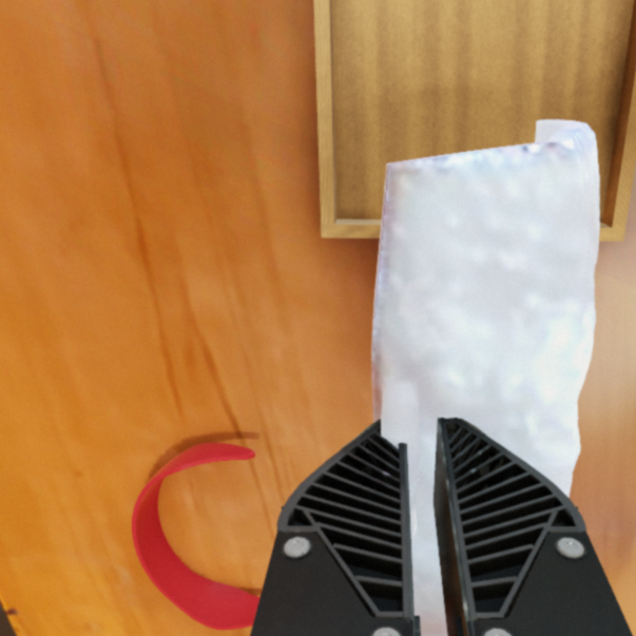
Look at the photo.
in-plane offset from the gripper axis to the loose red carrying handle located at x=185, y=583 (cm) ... 16.4 left, 26.8 down
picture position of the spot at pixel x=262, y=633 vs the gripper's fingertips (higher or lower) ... lower
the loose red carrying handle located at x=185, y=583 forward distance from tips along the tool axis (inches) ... 8.8
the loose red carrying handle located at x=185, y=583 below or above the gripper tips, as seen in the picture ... below
